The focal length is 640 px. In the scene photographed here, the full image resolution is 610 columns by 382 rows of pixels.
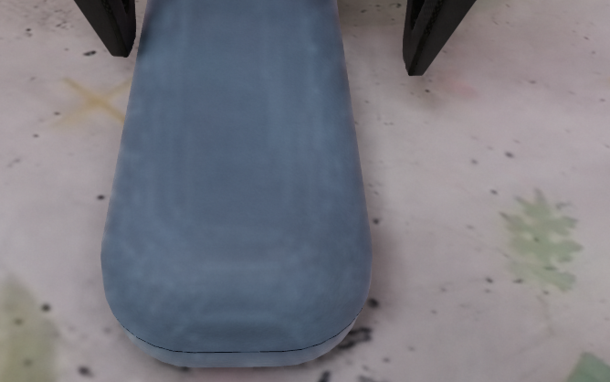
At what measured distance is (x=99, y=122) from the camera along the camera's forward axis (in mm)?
197

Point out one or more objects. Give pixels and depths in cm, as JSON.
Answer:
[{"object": "blue gray case", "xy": [252, 73], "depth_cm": 16.1}]

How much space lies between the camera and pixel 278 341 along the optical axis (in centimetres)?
13.0

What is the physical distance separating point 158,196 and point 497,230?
96mm

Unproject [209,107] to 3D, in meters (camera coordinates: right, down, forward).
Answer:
(-0.023, -0.020, 0.152)

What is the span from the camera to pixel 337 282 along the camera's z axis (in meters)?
0.129

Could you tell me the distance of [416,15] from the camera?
175 mm

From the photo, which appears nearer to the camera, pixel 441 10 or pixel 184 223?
pixel 184 223

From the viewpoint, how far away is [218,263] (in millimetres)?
125

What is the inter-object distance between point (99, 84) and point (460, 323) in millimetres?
134

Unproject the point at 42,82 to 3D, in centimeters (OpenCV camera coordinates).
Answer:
(-8.5, -3.5, 20.7)

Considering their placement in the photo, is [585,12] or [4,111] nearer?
[4,111]

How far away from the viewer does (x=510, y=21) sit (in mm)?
247

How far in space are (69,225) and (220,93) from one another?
0.056 metres

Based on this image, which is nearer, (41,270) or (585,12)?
(41,270)

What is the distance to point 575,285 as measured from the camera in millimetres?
169

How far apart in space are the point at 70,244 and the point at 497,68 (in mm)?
153

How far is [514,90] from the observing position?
22.0cm
